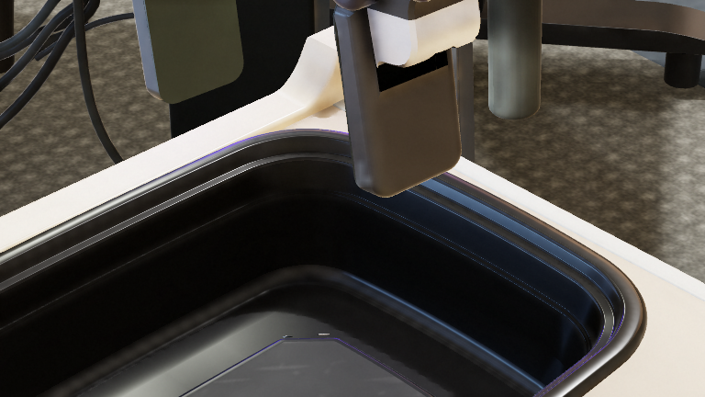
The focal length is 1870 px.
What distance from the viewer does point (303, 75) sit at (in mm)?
673

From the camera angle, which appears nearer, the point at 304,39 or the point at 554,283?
the point at 554,283

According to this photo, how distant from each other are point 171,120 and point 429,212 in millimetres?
482

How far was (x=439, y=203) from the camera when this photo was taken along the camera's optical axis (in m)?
0.546

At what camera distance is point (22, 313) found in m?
0.515

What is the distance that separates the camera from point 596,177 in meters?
1.925

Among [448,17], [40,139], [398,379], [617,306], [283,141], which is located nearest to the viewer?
[448,17]

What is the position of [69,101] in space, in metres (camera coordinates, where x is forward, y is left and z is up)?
(2.064, 0.312, 0.107)

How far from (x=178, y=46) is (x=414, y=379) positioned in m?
0.169

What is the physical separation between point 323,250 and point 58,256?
0.298ft

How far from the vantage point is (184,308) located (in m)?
0.555

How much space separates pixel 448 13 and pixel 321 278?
25.6cm

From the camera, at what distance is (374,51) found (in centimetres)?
33.6

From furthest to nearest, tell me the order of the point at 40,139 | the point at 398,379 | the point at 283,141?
1. the point at 40,139
2. the point at 283,141
3. the point at 398,379

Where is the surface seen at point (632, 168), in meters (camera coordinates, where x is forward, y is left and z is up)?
(1.939, -0.289, 0.031)

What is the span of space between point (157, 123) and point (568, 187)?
451mm

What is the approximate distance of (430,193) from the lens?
55.0 cm

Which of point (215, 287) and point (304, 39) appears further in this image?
point (304, 39)

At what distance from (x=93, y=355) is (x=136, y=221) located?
1.57 inches

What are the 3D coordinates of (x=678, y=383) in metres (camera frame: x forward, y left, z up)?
(0.538, -0.094, -0.053)

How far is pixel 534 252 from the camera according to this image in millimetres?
525

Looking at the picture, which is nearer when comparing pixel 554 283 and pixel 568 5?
pixel 554 283

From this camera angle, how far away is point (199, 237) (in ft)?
1.812
